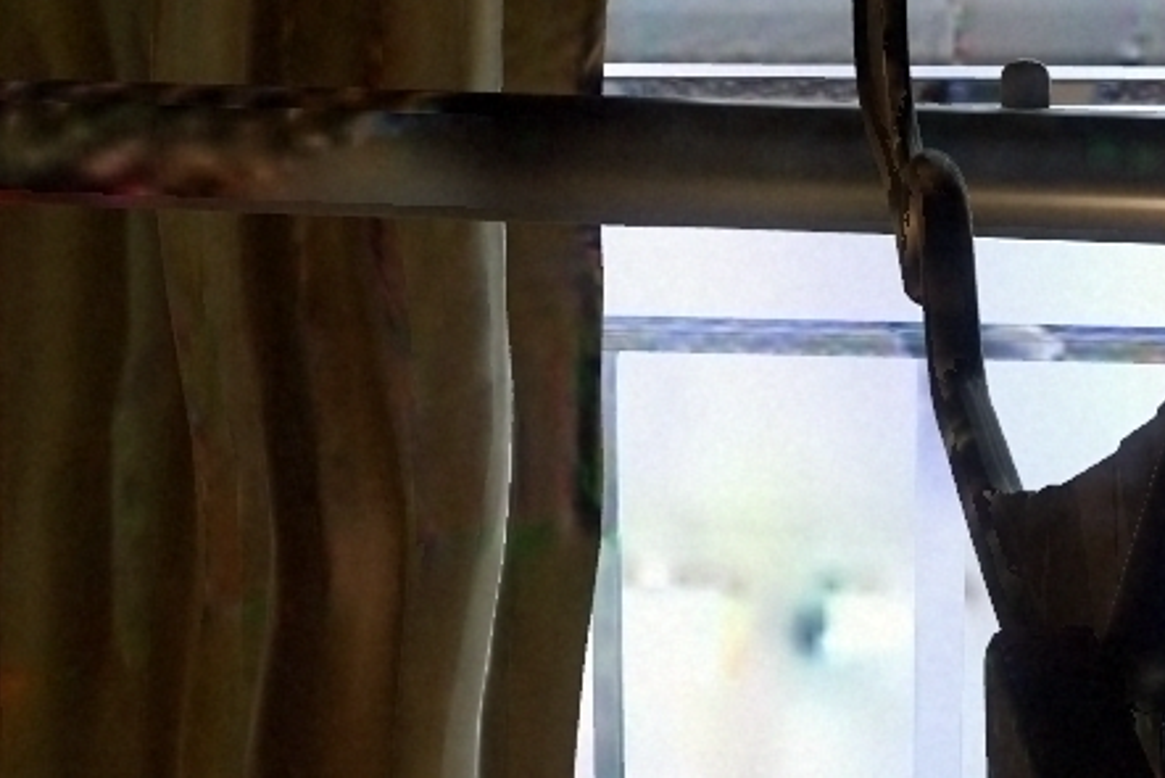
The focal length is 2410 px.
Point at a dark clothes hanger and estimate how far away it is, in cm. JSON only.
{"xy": [1092, 560], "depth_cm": 16.8}
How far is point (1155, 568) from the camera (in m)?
0.141
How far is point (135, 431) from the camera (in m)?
1.255
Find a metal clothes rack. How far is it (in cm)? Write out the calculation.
Pixel: (720, 178)
Edges: (298, 212), (302, 87)
Size in pixels = √((302 - 298)² + (212 - 87)²) = 125 px
Actual size ≈ 2.2 cm
Distance from the camera = focal length · actual size / size in pixels = 2410 · 2.2 / 125 = 42.4 cm
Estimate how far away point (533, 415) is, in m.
1.242
